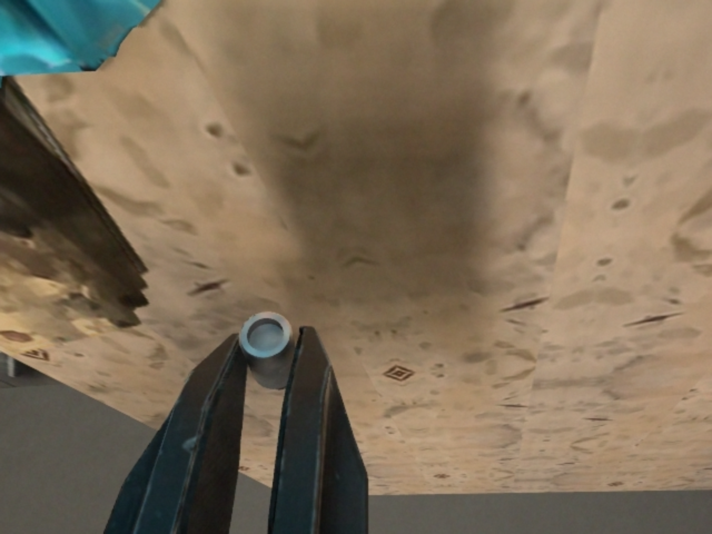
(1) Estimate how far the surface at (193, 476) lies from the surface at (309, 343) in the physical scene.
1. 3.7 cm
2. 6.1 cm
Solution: 1
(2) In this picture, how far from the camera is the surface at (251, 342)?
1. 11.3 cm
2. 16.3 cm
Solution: 1
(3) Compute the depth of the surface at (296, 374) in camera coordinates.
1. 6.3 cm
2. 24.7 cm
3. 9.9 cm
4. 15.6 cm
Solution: 3
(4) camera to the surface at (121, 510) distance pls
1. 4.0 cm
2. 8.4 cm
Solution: 2
